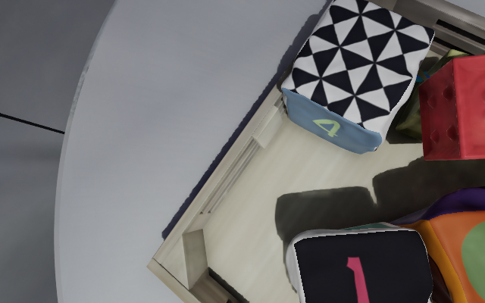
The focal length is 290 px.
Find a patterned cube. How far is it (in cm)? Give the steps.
Location: (338, 97)
Edges: (325, 140), (391, 10)
Span in pixels = sqrt((391 - 325)^2 + (140 - 10)^2) = 146 px
True span: about 10.3 cm
Distance from the camera = focal length * true span / span in pixels = 290 * 10.3 / 146 = 20.5 cm
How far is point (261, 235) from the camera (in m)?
0.27
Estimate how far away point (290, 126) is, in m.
0.28
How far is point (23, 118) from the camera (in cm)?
63.7
